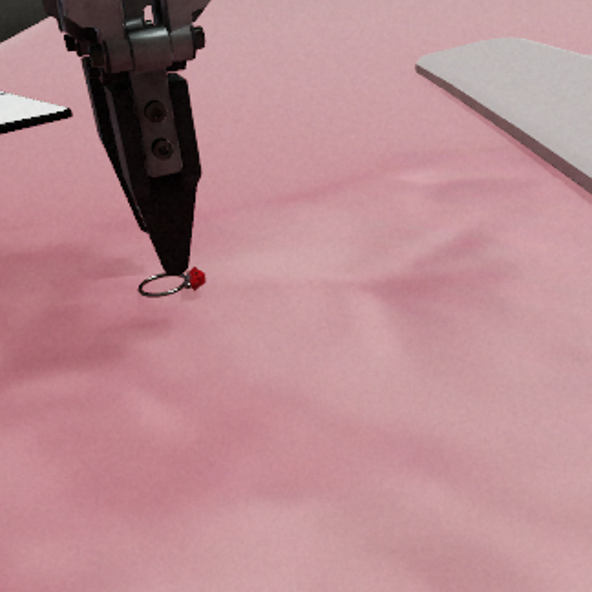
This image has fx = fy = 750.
Estimate how far from the lens the phone at x=11, y=114 is. Round it. 46 centimetres
Given the surface at x=521, y=424 and the surface at x=42, y=203, return the one farther from the camera. The surface at x=42, y=203
the depth at the surface at x=454, y=300? Round it. 25 centimetres
I'm wondering how far the surface at x=42, y=203 is from the phone at x=11, y=114. Round it. 16 centimetres
In this picture, how far from the camera is the surface at x=578, y=474? Round it. 17 centimetres
Okay, how far behind the surface at x=507, y=234 does the surface at x=470, y=41 sit? Round it. 45 centimetres
